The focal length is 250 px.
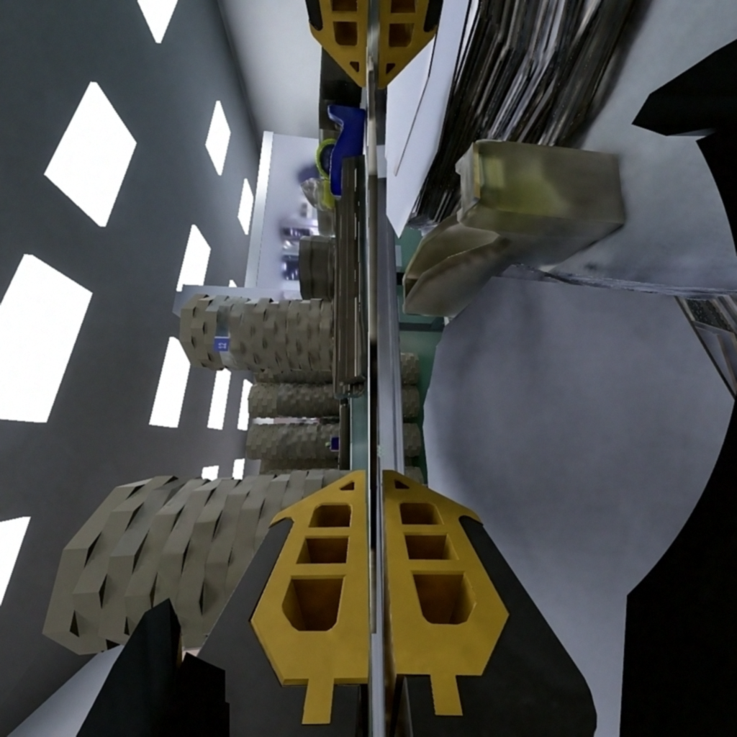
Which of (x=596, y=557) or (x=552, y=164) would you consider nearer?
(x=596, y=557)

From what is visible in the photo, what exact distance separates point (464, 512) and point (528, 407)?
0.542ft

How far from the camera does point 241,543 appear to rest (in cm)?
60.8

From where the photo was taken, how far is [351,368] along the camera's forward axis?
1.673 ft

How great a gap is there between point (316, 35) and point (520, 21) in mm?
177

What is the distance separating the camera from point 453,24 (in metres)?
0.205

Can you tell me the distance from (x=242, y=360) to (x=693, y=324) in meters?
1.366

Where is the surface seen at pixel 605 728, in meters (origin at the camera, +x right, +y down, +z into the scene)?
(0.133, 0.201, 0.142)

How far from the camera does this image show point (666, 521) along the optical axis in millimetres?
117

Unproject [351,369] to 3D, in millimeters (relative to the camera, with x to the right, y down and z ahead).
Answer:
(-34, 2, 509)

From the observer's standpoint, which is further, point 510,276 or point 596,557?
point 510,276

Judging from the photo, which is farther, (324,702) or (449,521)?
(449,521)

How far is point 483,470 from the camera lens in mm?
262

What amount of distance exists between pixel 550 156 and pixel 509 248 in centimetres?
6.5

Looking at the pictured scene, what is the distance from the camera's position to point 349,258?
1.871ft

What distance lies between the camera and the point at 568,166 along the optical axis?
0.637 ft

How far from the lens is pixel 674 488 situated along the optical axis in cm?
11.4
